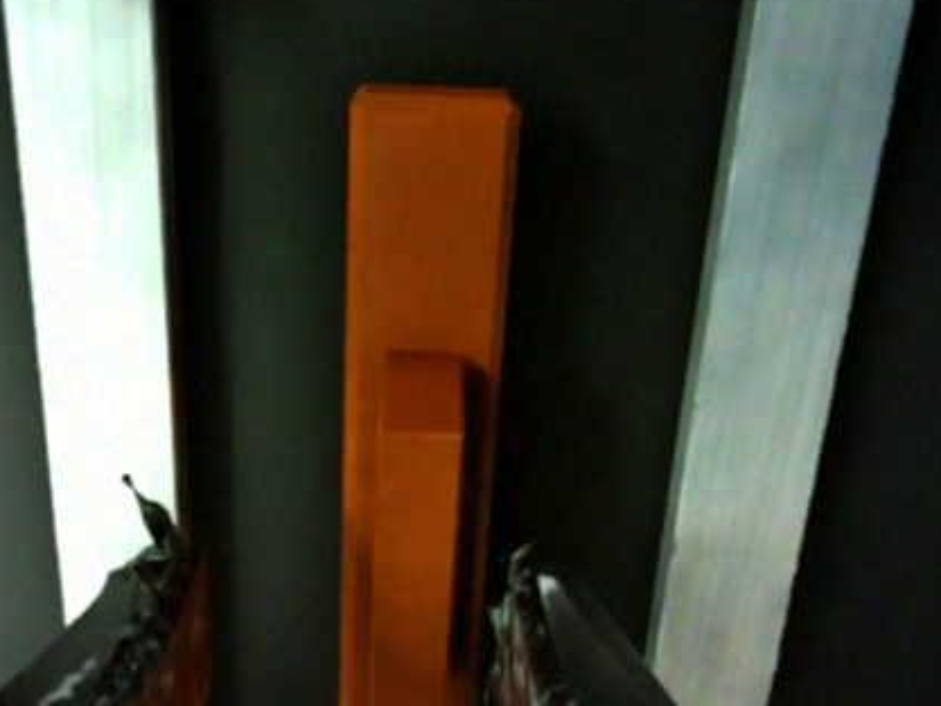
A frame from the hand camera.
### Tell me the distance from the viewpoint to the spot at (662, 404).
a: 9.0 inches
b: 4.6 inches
b

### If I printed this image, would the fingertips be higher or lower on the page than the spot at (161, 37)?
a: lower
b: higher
a

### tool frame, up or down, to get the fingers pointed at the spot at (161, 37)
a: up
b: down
a

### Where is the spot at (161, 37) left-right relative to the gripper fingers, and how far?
0.6 inches to the left

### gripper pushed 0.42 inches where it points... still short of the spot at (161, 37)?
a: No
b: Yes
b

